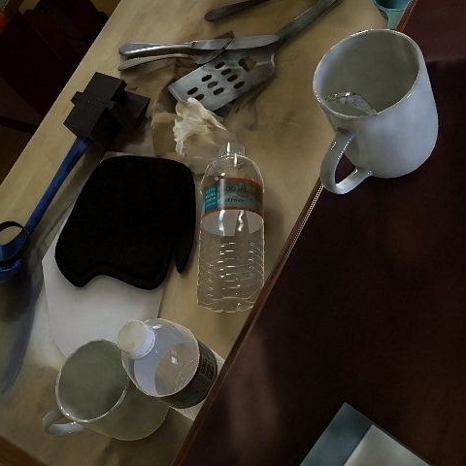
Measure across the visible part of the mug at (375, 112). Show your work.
True size ≈ 11.3 cm
Opposite edges: (369, 30), (381, 177)
Apparent size = √((381 − 369)² + (177 − 30)²) = 147 px
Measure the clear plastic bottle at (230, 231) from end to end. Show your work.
True size ≈ 19.5 cm
Opposite edges: (230, 142), (230, 312)
Apparent size = 312 − 142 = 170 px
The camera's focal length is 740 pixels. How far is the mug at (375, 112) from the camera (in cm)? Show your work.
Distance from the camera = focal length × true size / apparent size = 740 × 11.3 / 147 = 56.9 cm
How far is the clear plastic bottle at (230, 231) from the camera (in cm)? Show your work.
Distance from the camera = focal length × true size / apparent size = 740 × 19.5 / 170 = 84.9 cm
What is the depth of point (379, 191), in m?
0.610
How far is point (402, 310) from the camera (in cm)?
55.6
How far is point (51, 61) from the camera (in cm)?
210.7
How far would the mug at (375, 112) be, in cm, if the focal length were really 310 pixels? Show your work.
Distance from the camera = focal length × true size / apparent size = 310 × 11.3 / 147 = 23.8 cm
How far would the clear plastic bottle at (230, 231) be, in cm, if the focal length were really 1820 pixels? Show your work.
Distance from the camera = focal length × true size / apparent size = 1820 × 19.5 / 170 = 208.8 cm
